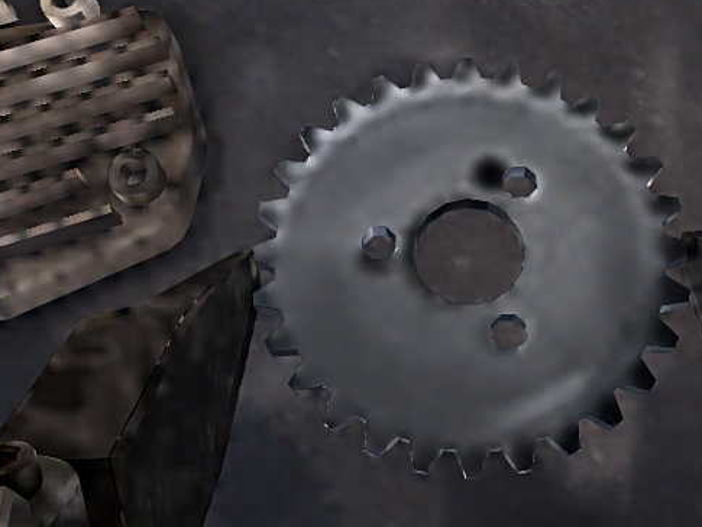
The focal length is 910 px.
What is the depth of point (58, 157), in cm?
22.6
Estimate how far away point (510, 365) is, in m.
0.125
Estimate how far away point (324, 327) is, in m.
0.127
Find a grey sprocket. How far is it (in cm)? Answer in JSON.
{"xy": [575, 242], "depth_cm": 13.0}
